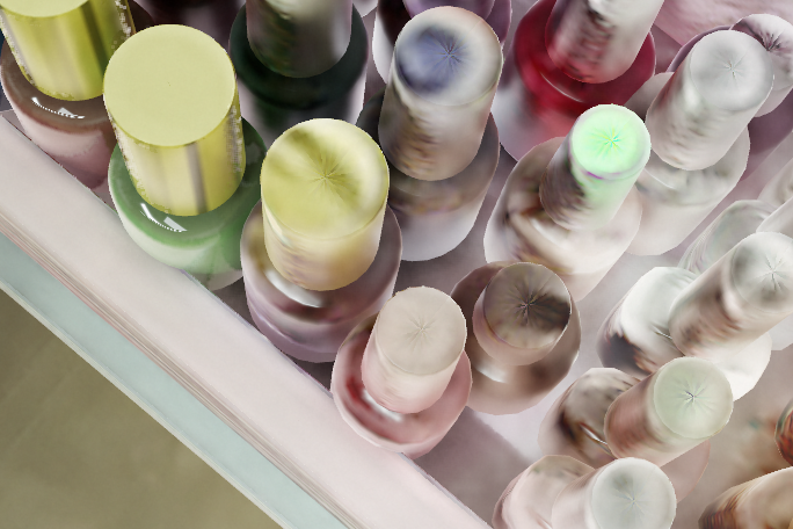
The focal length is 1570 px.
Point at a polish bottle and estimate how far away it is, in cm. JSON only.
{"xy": [412, 369], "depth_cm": 23.3}
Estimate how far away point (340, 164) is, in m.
0.236
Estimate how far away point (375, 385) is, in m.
0.257
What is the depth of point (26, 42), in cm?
24.8
